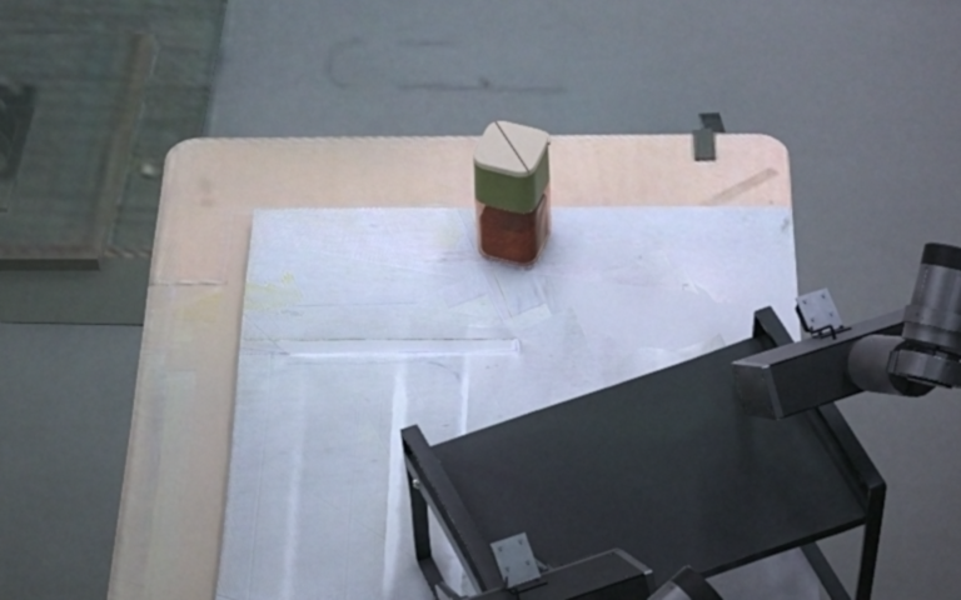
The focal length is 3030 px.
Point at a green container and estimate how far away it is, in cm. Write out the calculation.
Location: (513, 184)
Edges: (511, 122), (513, 265)
Size in the image = √((513 − 511)² + (265 − 122)²) = 143 px
Physical size ≈ 13.8 cm
Depth = focal length × physical size / size in the image = 3030 × 13.8 / 143 = 292.4 cm
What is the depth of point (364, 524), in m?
2.604
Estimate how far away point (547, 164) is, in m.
2.755
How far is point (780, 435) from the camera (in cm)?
245.8
